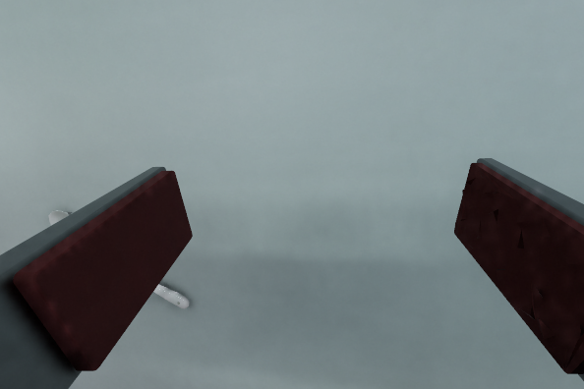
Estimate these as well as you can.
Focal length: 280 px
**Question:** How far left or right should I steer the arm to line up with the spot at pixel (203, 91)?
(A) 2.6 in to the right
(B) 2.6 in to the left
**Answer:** B

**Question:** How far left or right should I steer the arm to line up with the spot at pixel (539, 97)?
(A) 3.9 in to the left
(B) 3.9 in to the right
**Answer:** B

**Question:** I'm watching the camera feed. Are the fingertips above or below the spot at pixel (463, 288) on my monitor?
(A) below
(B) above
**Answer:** B

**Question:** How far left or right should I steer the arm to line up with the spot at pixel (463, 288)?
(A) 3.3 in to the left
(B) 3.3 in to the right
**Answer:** B

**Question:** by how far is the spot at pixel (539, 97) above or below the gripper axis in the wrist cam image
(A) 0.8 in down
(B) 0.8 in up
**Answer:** B

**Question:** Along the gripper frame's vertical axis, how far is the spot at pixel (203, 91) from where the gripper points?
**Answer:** 0.8 in up

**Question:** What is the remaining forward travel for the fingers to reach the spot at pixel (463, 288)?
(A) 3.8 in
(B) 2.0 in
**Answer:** B

